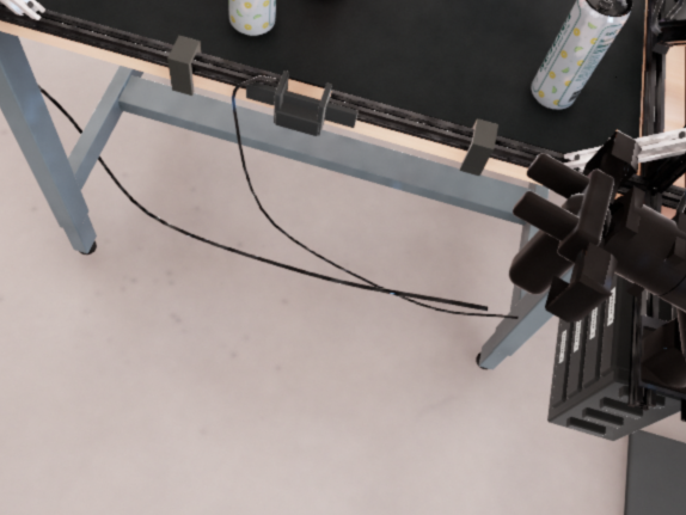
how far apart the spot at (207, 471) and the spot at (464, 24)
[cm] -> The direct distance between the spot at (207, 471) and the spot at (464, 24) works out to 101 cm.
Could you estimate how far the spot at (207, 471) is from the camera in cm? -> The range from the camera to the spot at (207, 471) is 140 cm.
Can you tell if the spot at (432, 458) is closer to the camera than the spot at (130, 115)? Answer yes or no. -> yes
